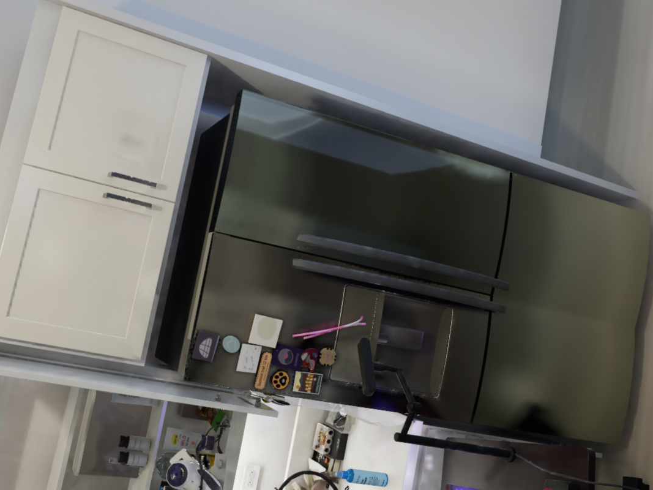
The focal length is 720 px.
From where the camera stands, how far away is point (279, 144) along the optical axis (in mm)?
2221

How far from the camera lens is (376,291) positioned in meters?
2.35

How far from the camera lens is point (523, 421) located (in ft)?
8.43

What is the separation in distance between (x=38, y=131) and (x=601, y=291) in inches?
80.75

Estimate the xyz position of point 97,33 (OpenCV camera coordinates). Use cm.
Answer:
(-69.8, -64.4, 215.7)

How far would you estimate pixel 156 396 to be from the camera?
208.7cm

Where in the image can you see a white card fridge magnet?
(261, 334)

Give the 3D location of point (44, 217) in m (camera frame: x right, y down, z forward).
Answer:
(-0.824, -0.081, 2.066)

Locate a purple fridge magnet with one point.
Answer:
(207,343)

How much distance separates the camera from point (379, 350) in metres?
2.42

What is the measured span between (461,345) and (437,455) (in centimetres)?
41.5

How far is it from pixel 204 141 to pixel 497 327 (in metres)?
1.30

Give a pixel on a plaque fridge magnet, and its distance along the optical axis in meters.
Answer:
[264, 373], 2.174 meters

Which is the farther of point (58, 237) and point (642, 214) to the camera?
point (642, 214)

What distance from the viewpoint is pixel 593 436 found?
106.24 inches

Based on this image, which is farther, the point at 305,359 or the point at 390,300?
the point at 390,300

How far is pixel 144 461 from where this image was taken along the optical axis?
8.197 ft

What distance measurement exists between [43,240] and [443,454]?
1.53m

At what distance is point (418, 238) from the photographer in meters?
2.41

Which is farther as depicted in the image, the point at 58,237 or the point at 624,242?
the point at 624,242
